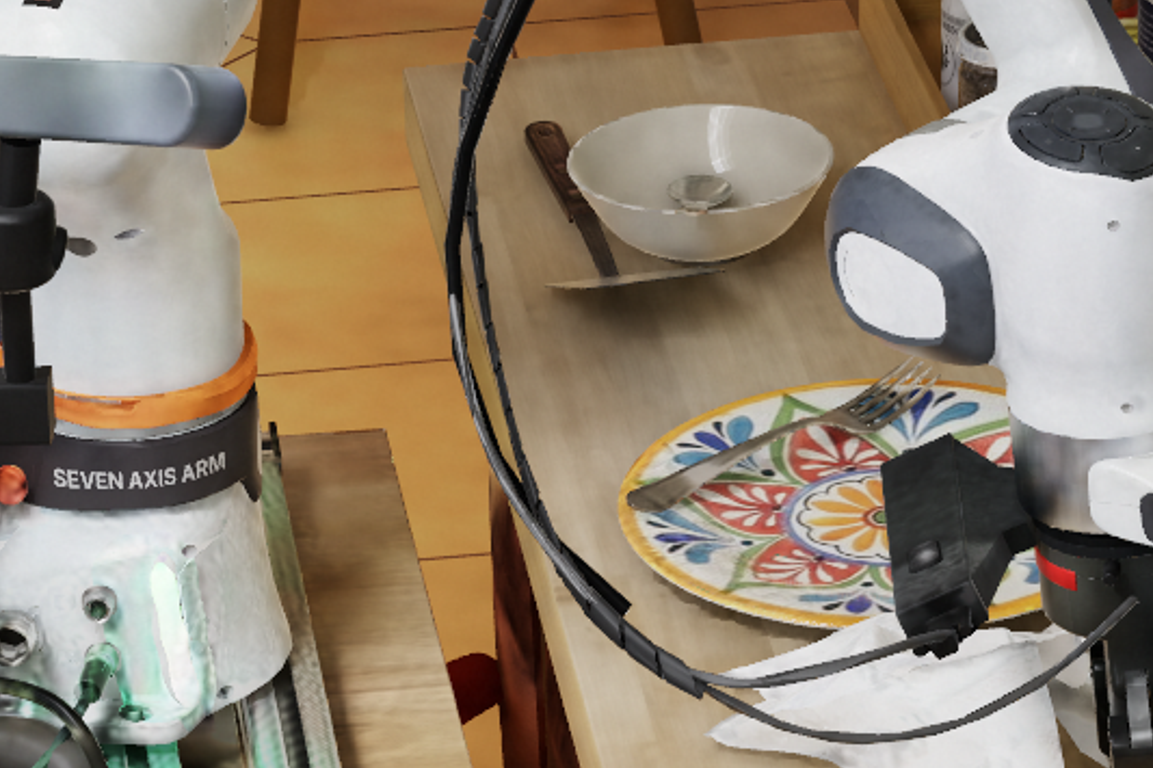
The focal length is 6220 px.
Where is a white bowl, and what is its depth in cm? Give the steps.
Position in the image: (613, 163)
Opposite edges: (575, 184), (819, 184)
Size in the image = 819 − 575 = 244 px
Actual size ≈ 13.0 cm
Depth = focal length × actual size / size in the image = 6220 × 13.0 / 244 = 331.4 cm
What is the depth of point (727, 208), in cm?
329.2
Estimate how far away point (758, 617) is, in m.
2.995
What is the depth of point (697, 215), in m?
3.292
